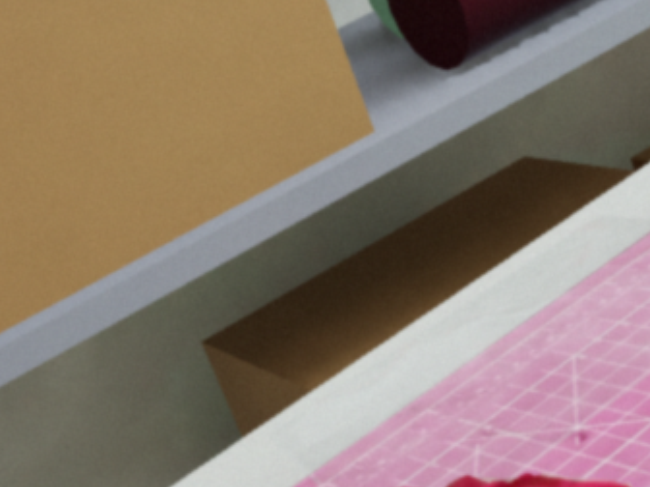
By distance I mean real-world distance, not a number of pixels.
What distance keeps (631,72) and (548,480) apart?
1.288 metres

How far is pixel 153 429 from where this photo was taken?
4.562 feet

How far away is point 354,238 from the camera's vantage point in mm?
1468

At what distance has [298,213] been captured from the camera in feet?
3.302

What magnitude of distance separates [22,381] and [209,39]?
462mm

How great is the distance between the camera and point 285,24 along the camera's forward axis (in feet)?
3.318

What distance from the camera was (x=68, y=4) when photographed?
937 mm

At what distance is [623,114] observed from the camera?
161.0cm

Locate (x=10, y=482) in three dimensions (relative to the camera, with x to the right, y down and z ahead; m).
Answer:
(-0.275, 0.209, 1.330)

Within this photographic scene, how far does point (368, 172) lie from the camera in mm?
1029

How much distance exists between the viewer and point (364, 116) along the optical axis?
105.0cm

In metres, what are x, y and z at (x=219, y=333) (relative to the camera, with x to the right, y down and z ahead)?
(-0.094, 0.080, 1.349)

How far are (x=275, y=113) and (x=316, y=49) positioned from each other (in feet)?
0.172

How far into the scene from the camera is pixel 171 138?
0.982 meters

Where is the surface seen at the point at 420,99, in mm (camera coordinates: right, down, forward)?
(69, -103, 1089)
